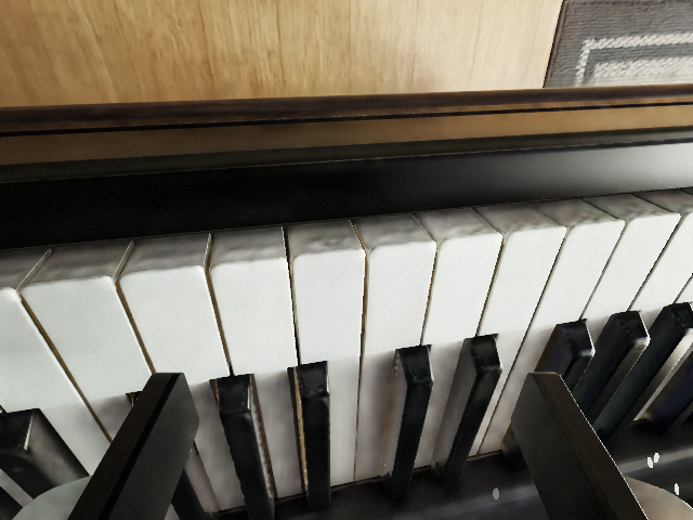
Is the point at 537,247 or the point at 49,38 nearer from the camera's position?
the point at 537,247

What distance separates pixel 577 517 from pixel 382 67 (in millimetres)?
849

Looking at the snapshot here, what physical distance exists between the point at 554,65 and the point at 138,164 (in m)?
1.01

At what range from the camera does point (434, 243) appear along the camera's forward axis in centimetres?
12.0

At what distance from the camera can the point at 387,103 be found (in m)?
0.17

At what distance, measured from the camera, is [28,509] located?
0.07 meters

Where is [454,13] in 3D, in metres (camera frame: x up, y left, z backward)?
(0.499, -0.218, -0.766)

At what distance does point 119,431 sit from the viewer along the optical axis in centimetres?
7.8

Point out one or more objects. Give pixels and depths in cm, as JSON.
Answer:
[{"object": "white piano key", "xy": [639, 246], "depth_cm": 14.1}]

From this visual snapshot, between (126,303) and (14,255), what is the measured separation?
0.123 ft

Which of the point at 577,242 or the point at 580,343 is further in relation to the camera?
the point at 580,343

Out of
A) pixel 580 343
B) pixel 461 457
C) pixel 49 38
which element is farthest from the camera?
pixel 49 38

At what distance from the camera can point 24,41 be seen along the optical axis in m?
0.65

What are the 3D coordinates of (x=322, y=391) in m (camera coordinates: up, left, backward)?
(-0.047, 0.009, -0.135)

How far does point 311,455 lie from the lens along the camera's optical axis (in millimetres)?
157

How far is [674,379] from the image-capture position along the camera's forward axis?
21.0 cm

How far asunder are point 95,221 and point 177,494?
110mm

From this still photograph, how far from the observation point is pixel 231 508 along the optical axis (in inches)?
7.36
